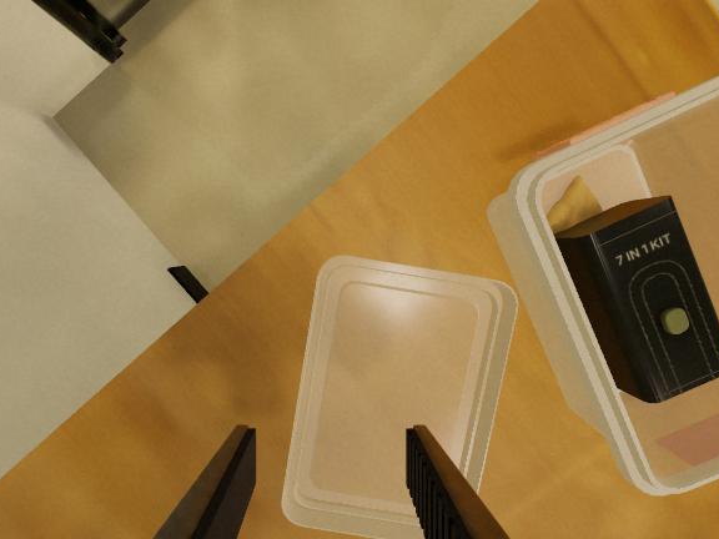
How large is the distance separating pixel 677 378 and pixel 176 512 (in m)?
0.21

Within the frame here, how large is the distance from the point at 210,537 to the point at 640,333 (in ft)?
0.63

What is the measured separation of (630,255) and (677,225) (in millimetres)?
24

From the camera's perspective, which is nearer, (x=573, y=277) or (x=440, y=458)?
(x=440, y=458)

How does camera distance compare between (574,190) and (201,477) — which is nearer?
(201,477)

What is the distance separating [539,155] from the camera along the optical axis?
0.509ft

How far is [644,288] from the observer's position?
0.16 metres

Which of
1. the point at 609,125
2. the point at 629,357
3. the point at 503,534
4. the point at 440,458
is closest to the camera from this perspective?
the point at 503,534

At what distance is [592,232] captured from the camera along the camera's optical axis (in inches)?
6.11

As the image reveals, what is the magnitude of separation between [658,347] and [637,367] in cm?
1.3

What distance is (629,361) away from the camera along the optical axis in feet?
0.54

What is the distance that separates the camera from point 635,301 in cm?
15.9

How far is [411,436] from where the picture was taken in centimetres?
10.9

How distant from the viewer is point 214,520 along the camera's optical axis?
68 mm

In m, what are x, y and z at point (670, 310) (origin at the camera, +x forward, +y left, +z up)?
(0.159, -0.140, -0.018)

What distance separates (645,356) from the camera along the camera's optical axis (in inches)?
6.39

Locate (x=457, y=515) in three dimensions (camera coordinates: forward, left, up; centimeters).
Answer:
(7.5, -2.1, -5.7)
